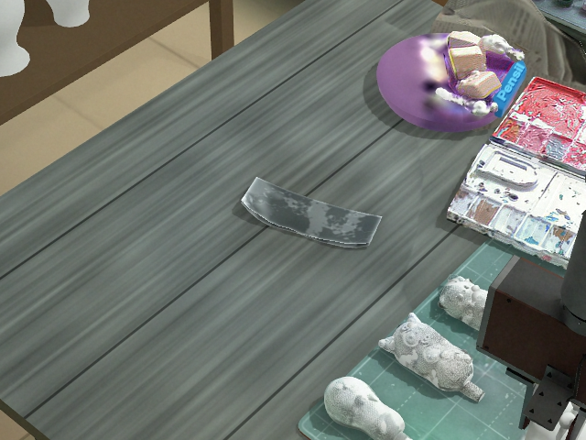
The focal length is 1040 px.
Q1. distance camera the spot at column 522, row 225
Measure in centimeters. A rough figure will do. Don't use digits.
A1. one hundred fourteen centimetres

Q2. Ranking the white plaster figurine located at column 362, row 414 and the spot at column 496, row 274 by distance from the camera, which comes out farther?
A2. the spot at column 496, row 274

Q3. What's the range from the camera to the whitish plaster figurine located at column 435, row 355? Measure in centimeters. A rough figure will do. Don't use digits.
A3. one hundred centimetres

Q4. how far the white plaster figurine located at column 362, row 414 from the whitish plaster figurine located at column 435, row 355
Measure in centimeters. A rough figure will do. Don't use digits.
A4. ten centimetres

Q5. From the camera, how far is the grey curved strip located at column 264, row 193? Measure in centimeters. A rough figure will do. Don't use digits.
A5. one hundred seventeen centimetres

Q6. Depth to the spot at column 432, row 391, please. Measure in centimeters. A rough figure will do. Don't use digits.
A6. one hundred centimetres

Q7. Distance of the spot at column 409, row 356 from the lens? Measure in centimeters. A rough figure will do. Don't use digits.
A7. one hundred one centimetres

